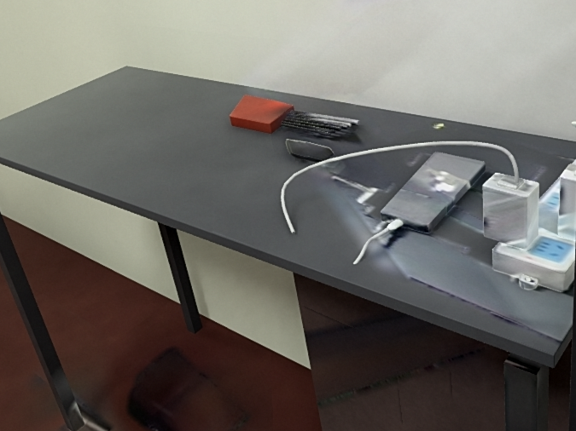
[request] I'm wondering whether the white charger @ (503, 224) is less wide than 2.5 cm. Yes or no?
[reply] No.
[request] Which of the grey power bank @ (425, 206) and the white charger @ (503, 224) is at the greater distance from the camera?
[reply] grey power bank
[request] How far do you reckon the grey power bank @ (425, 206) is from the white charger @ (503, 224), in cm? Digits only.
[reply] 13.6
